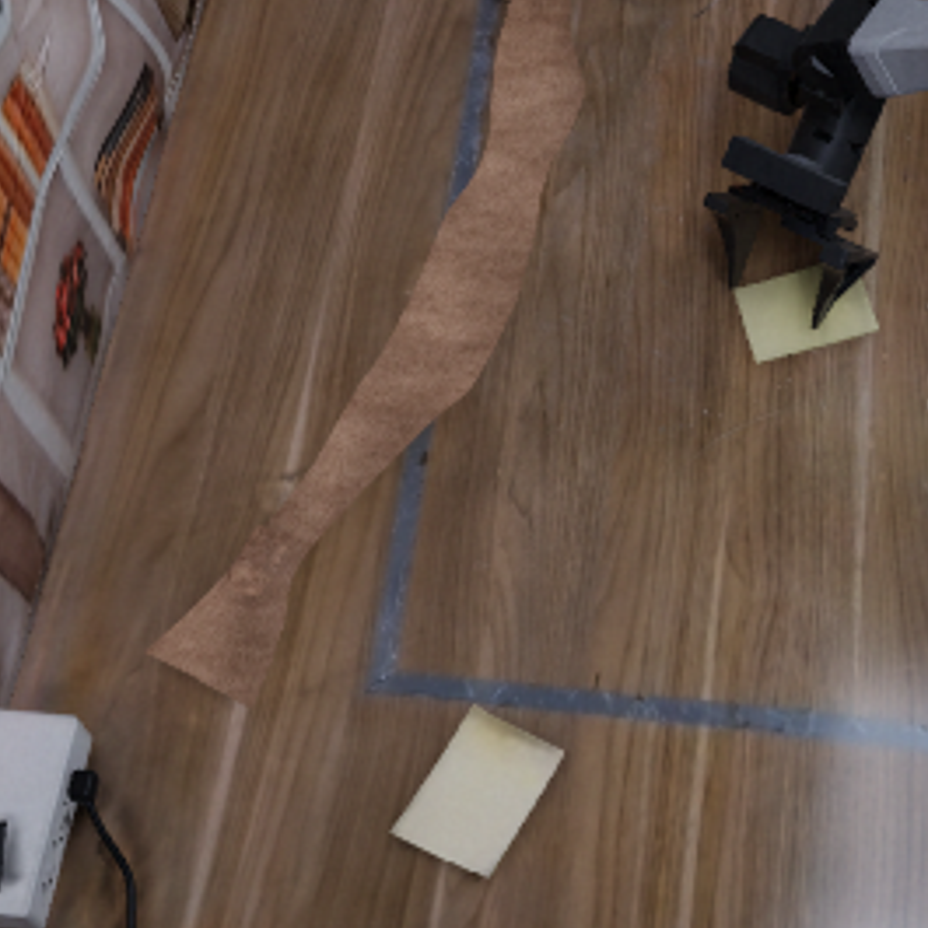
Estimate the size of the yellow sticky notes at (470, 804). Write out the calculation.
True size ≈ 10.5 cm
Edges: (438, 857), (516, 729)
Size in pixels = √((516 − 438)² + (857 − 729)²) = 150 px
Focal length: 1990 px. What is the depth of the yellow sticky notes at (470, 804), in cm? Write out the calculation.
Depth = focal length × true size ÷ size in pixels = 1990 × 10.5 ÷ 150 = 139.3 cm
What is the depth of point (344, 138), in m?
1.751
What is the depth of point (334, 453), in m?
1.581
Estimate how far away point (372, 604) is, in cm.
151.6
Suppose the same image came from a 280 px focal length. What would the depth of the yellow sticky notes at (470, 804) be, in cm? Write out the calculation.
Depth = focal length × true size ÷ size in pixels = 280 × 10.5 ÷ 150 = 19.6 cm
